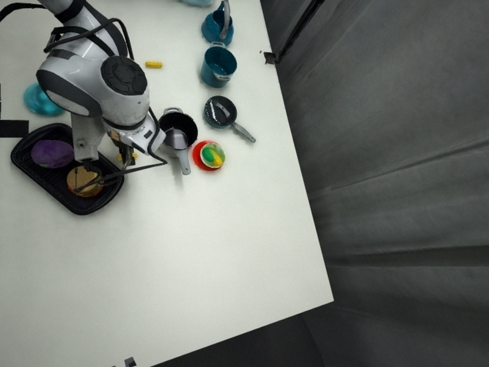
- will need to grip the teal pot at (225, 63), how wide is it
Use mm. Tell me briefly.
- Approximately 108 millimeters.
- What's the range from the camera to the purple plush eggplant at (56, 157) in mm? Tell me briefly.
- Maybe 641 millimeters.
